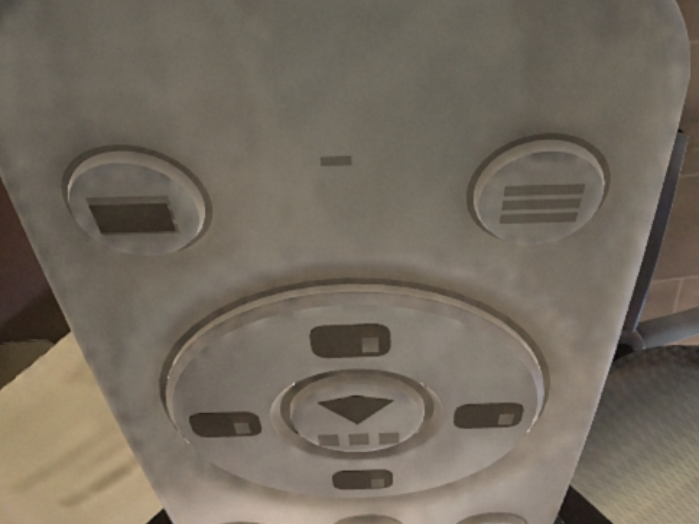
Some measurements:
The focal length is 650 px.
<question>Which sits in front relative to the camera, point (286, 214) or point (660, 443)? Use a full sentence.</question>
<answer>In the depth comparison of point (286, 214) and point (660, 443), the closer one is point (286, 214).</answer>
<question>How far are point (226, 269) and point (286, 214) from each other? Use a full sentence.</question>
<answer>Between point (226, 269) and point (286, 214), the distance is 0.006 meters.</answer>
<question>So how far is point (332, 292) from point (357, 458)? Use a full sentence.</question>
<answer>The straight-line distance between point (332, 292) and point (357, 458) is 0.021 meters.</answer>
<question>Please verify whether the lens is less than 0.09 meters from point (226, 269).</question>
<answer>yes</answer>
